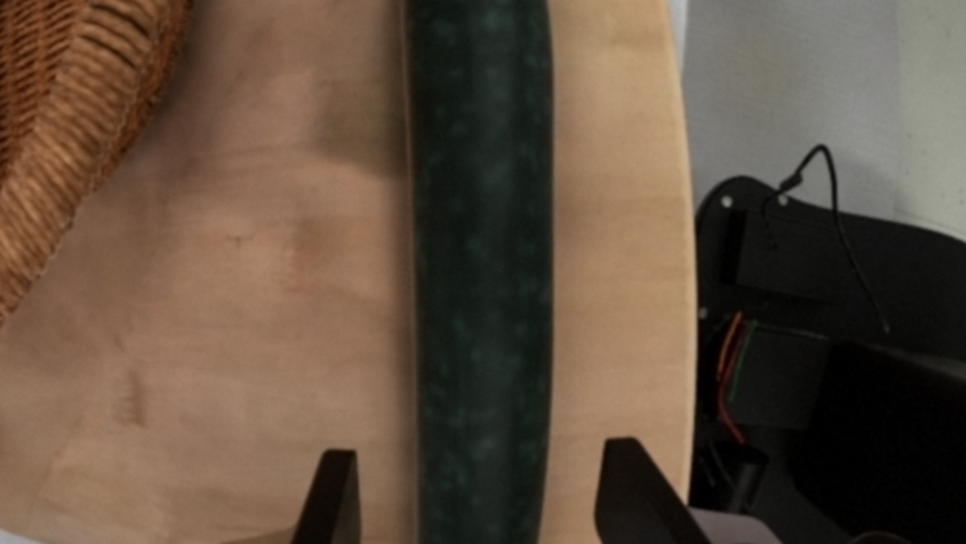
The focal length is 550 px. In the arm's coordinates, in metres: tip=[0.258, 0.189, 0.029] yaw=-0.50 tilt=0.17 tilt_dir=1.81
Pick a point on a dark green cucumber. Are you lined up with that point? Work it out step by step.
Dark green cucumber: pixel (503, 304)
Where the gripper would land: (483, 436)
Gap right in the picture ≈ 0.004 m
Gap up in the picture ≈ 0.032 m
Picture right, in the arm's axes = (cos(yaw), sin(yaw)) = (cos(-0.50), sin(-0.50)) = (0.878, -0.479)
Picture up, in the arm's axes = (-sin(yaw), cos(yaw)) = (0.479, 0.878)
Move = gap right × picture right + gap up × picture up = 0.004 × (0.878, -0.479) + 0.032 × (0.479, 0.878) = (0.019, 0.026) m
Target = tip + move = (0.258, 0.189) + (0.019, 0.026) = (0.277, 0.215) m
Distance to move = √(0.019² + 0.026²) = 0.032 m
Lined up (within 0.02 m)? 0.032 ≥ 0.02, so no
